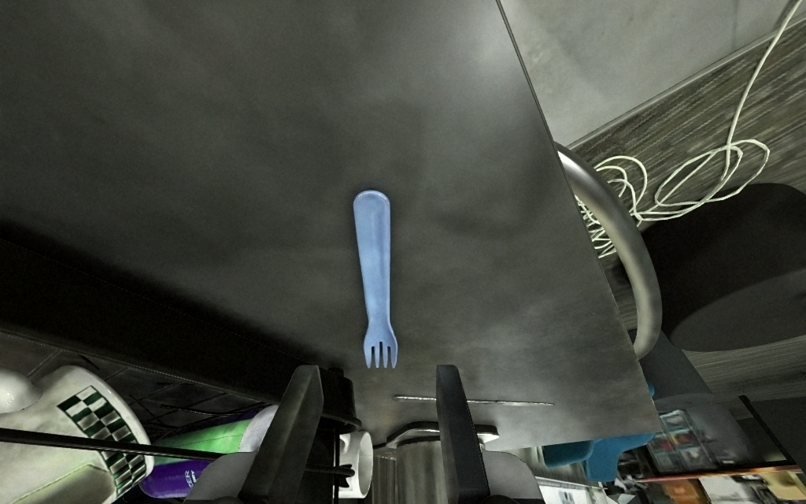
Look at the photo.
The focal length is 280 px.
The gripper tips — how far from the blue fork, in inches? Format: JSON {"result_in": 2.5}
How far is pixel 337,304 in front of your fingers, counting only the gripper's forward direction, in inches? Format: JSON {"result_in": 3.3}
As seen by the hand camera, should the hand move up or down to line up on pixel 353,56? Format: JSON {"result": "up"}
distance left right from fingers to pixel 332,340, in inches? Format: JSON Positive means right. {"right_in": -1.9}
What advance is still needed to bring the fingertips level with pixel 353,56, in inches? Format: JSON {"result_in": 1.2}
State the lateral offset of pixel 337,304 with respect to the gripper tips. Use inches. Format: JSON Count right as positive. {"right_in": -1.4}
